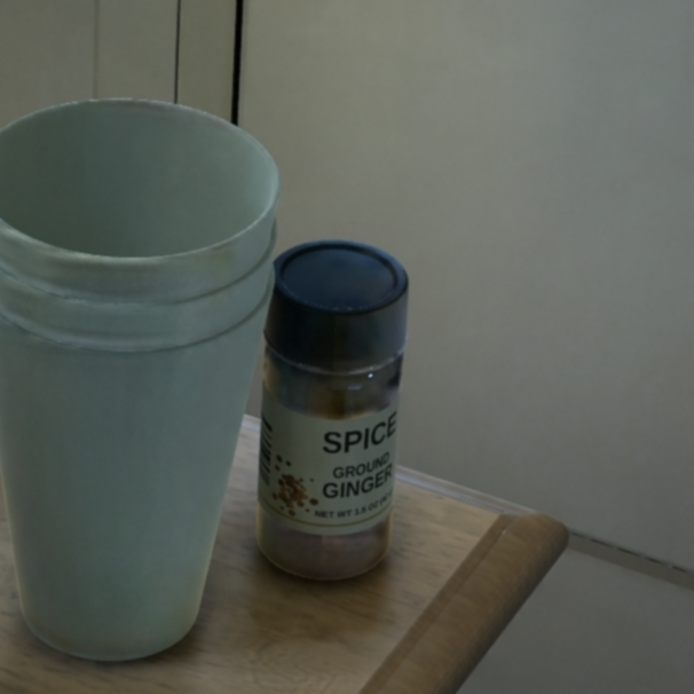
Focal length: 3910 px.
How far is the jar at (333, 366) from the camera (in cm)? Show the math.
Actual size: about 11.0 cm
Edge pixels: (325, 579), (339, 239)
Size in pixels = sqrt((339 - 325)^2 + (579 - 239)^2) = 340 px
Depth = focal length * actual size / size in pixels = 3910 * 11.0 / 340 = 126.5 cm
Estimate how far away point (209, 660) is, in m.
1.218
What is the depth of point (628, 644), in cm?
245.6
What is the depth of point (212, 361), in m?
1.143
